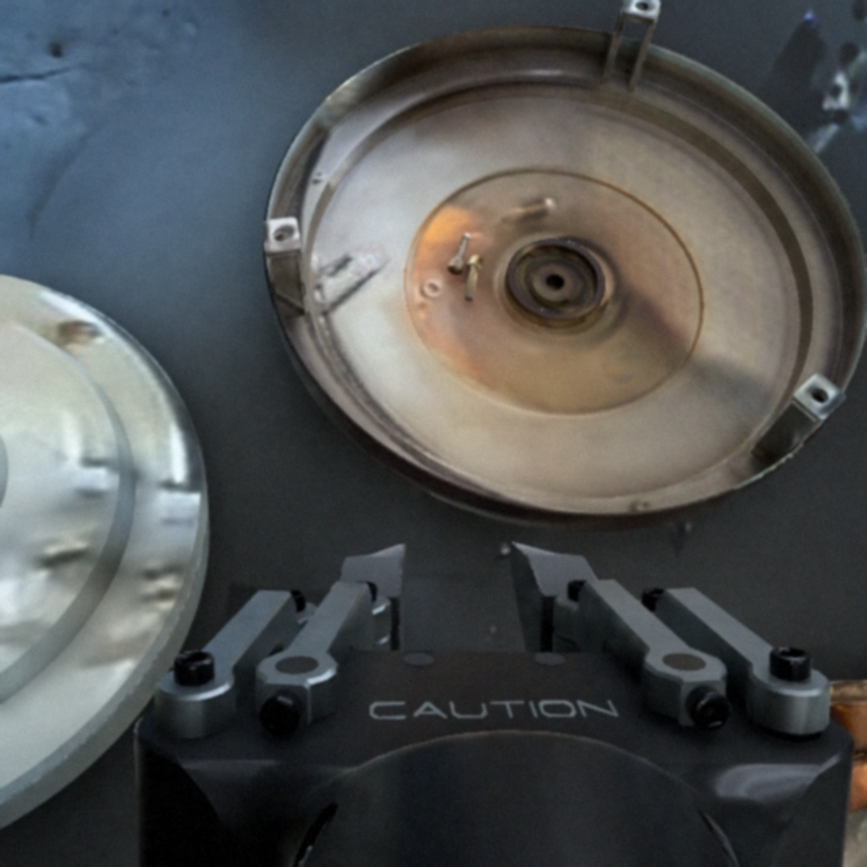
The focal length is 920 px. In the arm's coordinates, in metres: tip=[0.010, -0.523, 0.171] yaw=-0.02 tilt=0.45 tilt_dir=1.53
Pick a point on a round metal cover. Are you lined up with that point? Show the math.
Round metal cover: at (591, 225)
Spot straight below the gripper: (445, 595)
Gap right in the picture ≈ 0.057 m
Gap up in the picture ≈ 0.141 m
Picture right, in the arm's axes = (cos(yaw), sin(yaw)) = (cos(-0.02), sin(-0.02)) = (1.000, -0.020)
Picture up, in the arm's axes = (-sin(yaw), cos(yaw)) = (0.020, 1.000)
Move = gap right * picture right + gap up * picture up = 0.057 * (1.000, -0.020) + 0.141 * (0.020, 1.000) = (0.060, 0.140) m
Target = tip + move = (0.010, -0.523) + (0.060, 0.140) = (0.070, -0.383) m
Length of the move = sqrt(0.060^2 + 0.140^2) = 0.152 m
Lined up (within 0.02 m)? 0.152 >= 0.02, so no
